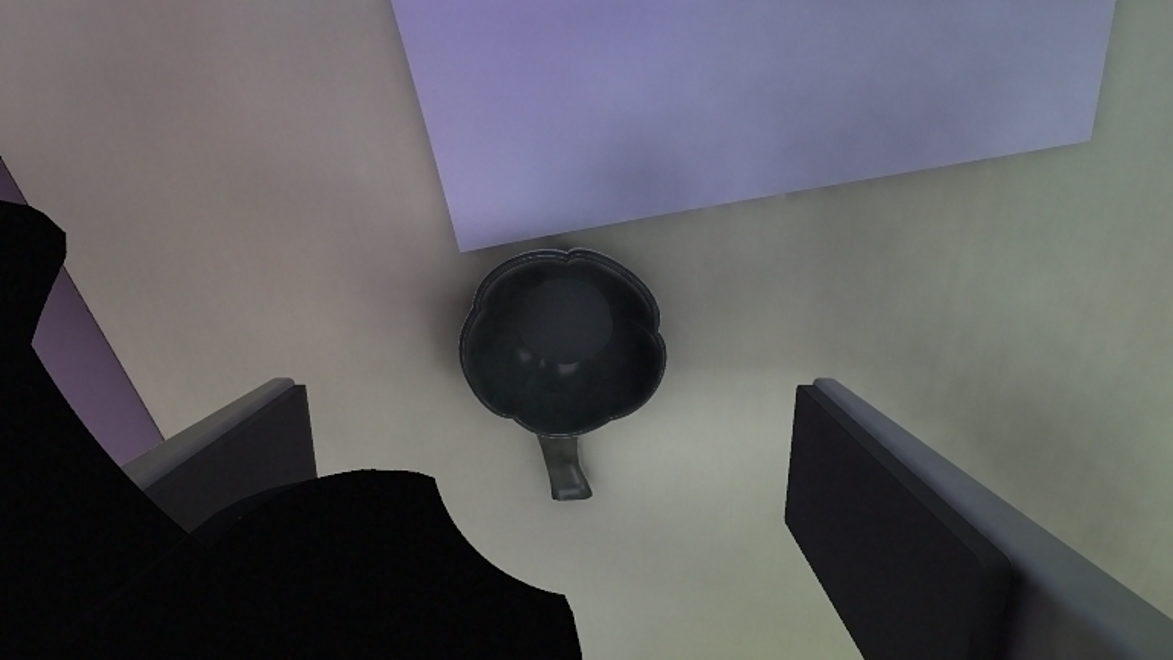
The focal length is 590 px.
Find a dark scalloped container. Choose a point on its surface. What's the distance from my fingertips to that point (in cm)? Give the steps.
Where the fingertips would meet: at (554, 454), depth ≈ 11.0 cm
Dark scalloped container: at (604, 364), depth ≈ 20.7 cm
Ahead = object depth − fingertip depth = 20.7 − 11.0 = 9.7 cm
Right of the fingertips ≈ 1.2 cm
Down from the fingertips ≈ -1.1 cm
Total distance = √(ahead² + right² + down²) = √(9.7² + 1.2² + (-1.1)²) = 9.8 cm
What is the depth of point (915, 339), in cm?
21.2
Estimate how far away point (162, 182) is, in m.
0.186
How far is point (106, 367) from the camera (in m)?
0.212
